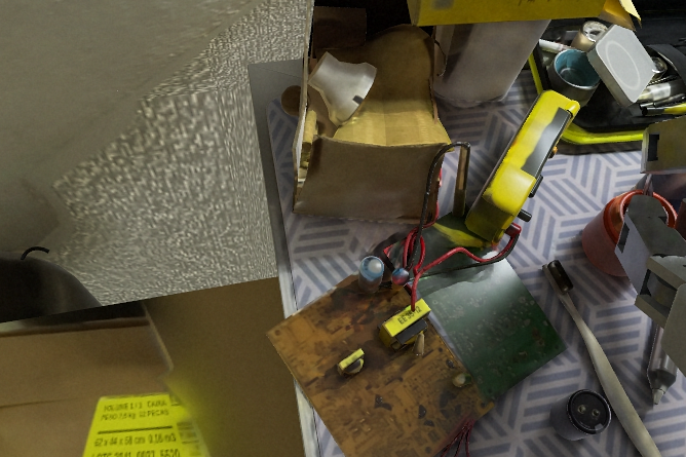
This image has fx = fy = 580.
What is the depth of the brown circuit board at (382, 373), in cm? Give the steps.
True size: about 16.2 cm
Endpoints: (328, 290), (435, 454)
Apparent size = sqrt((435 - 328)^2 + (454 - 290)^2) = 196 px
Depth = focal length * true size / apparent size = 580 * 16.2 / 196 = 47.9 cm
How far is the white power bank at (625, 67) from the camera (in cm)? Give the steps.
True size: about 7.5 cm
Endpoints: (602, 34), (642, 92)
Apparent size = sqrt((642 - 602)^2 + (92 - 34)^2) = 70 px
Depth = focal length * true size / apparent size = 580 * 7.5 / 70 = 62.1 cm
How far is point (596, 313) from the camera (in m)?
0.531
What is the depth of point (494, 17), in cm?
50.2
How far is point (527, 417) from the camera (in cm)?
48.4
